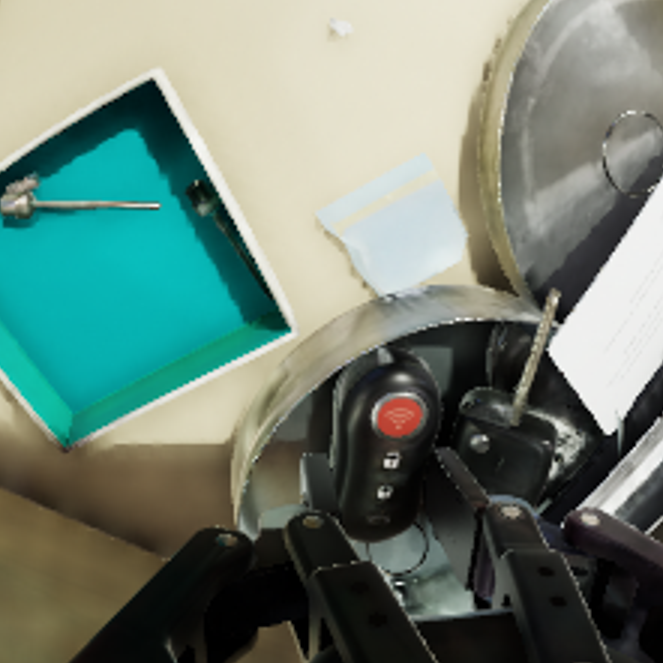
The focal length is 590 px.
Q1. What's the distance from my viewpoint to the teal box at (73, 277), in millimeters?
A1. 141 millimeters.

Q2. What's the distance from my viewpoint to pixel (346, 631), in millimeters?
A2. 81 millimeters.

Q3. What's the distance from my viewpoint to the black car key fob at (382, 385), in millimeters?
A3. 153 millimeters.

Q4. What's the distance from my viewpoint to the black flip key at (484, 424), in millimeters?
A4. 163 millimeters.

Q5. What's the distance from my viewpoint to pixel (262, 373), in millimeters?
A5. 169 millimeters.

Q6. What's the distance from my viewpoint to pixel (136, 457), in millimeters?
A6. 171 millimeters.

